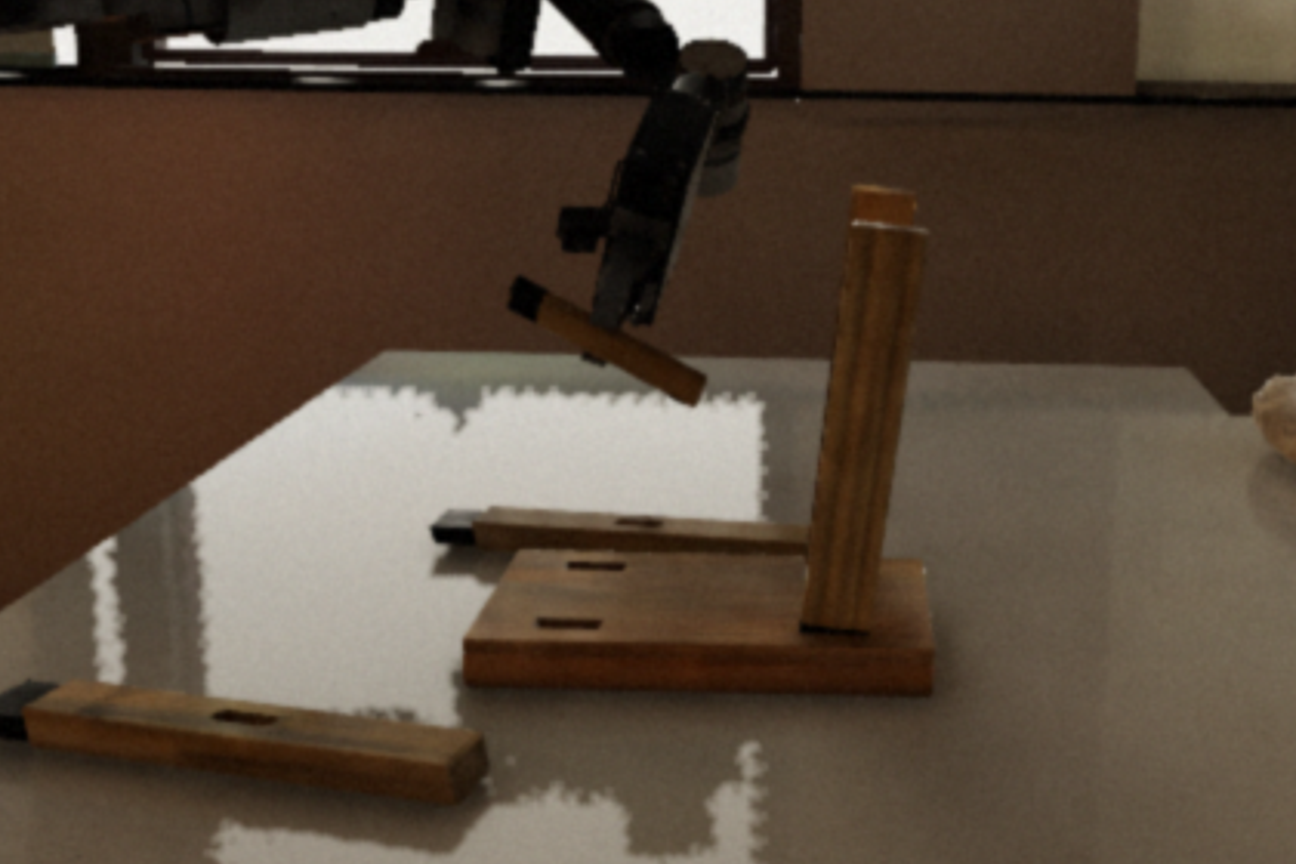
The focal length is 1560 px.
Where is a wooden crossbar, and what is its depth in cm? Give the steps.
Pixel: (615, 353)
Opposite edges: (509, 288), (702, 394)
Size in pixels = √((702 - 509)² + (394 - 288)²) = 220 px
True size ≈ 13.8 cm
Depth = focal length · true size / size in pixels = 1560 · 13.8 / 220 = 97.9 cm
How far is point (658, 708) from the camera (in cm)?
75.0
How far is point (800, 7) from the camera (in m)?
2.379
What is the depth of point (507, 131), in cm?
232.7
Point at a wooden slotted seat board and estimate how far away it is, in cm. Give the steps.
Pixel: (590, 600)
Opposite edges: (475, 618), (931, 628)
Size in pixels = √((931 - 475)² + (628 - 618)²) = 456 px
True size ≈ 23.1 cm
Depth = focal length · true size / size in pixels = 1560 · 23.1 / 456 = 79.0 cm
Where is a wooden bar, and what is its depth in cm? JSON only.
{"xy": [433, 776], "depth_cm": 64.7}
